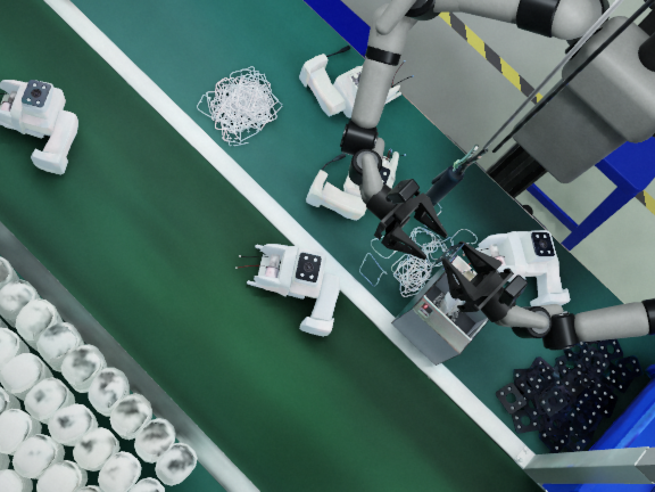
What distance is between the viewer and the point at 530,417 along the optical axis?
1.757 meters

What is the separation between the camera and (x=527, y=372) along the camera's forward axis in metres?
1.778

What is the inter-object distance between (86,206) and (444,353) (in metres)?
0.788

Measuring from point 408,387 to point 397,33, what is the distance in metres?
0.714

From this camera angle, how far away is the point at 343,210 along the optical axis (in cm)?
175.4

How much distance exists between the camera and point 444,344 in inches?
64.24

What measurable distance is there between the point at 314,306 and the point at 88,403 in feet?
1.596

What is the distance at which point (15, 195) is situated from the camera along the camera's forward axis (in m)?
1.678

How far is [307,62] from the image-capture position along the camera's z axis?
180.9 cm

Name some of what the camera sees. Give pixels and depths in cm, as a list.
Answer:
- white gaskets [239, 89]: 181.0 cm

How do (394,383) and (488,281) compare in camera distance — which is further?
(394,383)

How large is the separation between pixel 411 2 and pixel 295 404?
803 mm

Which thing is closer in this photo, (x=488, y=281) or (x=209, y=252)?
(x=488, y=281)

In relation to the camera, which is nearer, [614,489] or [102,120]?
[614,489]

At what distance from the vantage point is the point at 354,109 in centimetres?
155.6

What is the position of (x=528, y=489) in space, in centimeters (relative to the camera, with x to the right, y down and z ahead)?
(41.1, 49.7, 172.0)

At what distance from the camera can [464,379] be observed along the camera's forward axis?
5.763 feet

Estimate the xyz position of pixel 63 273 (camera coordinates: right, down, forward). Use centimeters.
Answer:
(-53.3, 5.6, 165.3)
